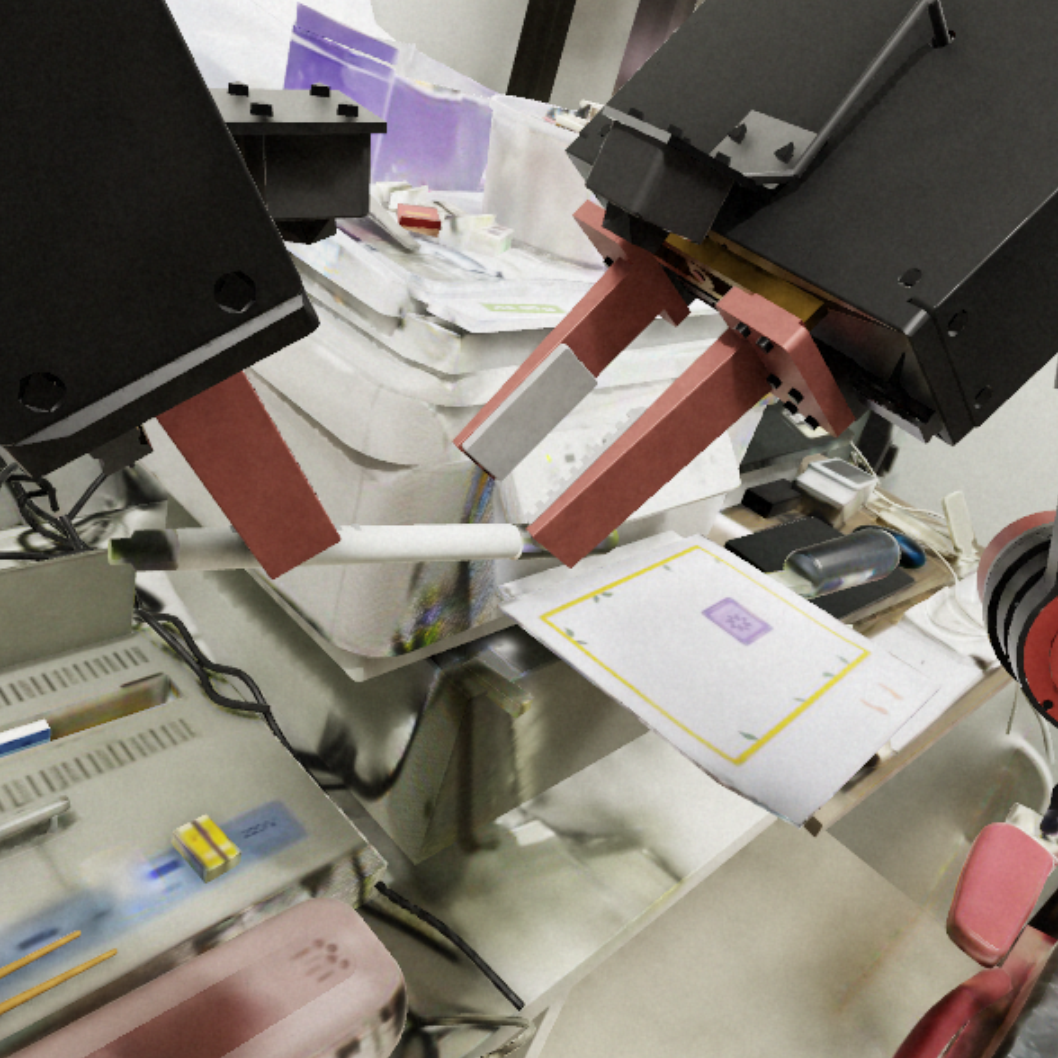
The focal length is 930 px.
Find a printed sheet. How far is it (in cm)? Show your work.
Location: (702, 666)
Opposite edges: (578, 575), (869, 759)
Size in pixels = sqrt((869 - 578)^2 + (759 - 575)^2) = 344 px
Actual size ≈ 19.6 cm
Depth = focal length * actual size / size in pixels = 930 * 19.6 / 344 = 53.0 cm
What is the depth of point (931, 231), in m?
0.191
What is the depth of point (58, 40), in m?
0.096
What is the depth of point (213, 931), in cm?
49.4
